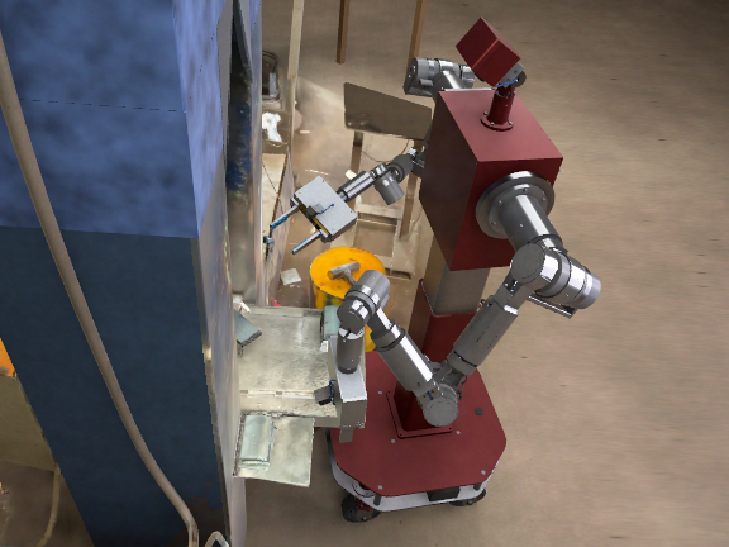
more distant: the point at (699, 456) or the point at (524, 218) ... the point at (699, 456)
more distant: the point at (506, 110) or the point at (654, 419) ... the point at (654, 419)
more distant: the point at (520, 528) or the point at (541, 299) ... the point at (520, 528)
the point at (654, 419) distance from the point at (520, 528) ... 0.8 metres
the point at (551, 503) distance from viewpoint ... 2.2 metres
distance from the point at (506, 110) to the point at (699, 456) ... 1.8 metres
